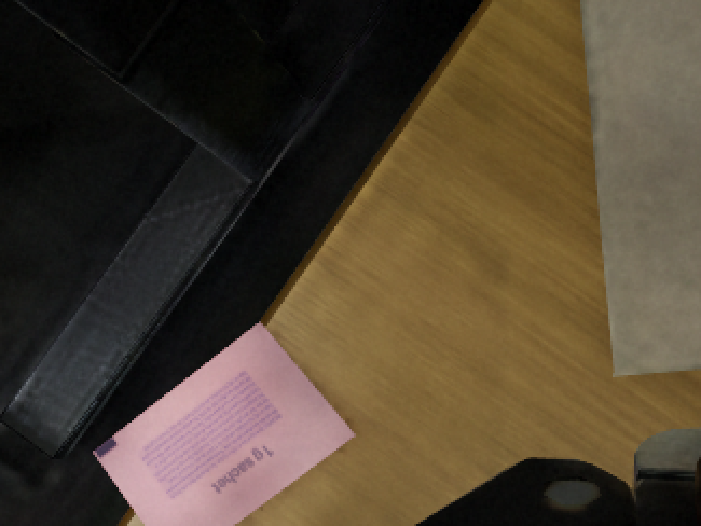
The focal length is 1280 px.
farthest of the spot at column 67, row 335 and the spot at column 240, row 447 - the spot at column 67, row 335
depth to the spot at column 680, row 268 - 0.30m
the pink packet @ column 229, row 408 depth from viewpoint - 0.31m
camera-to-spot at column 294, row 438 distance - 0.31m
